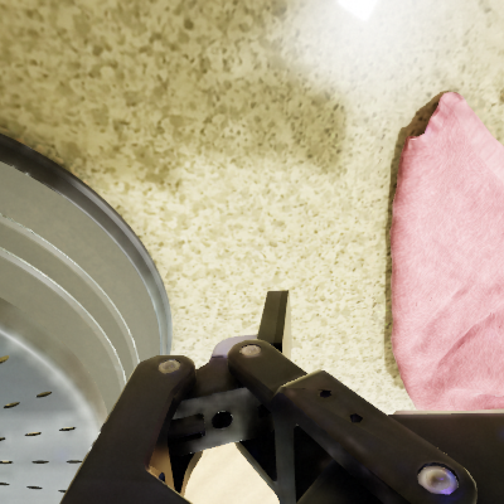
Lining up the fingers on the spot at (87, 434) means moving them 13.7 cm left and 8.0 cm down.
Projected onto the approach axis, the distance from the fingertips to the spot at (458, 270) comes to 12.9 cm.
As shown by the wrist cam, the gripper reaches the spot at (395, 179) in aim by moving up.
The spot at (395, 179) lies ahead of the gripper tips, along the gripper axis, by 11.8 cm.
From the hand's current position, the spot at (458, 270) is to the right.
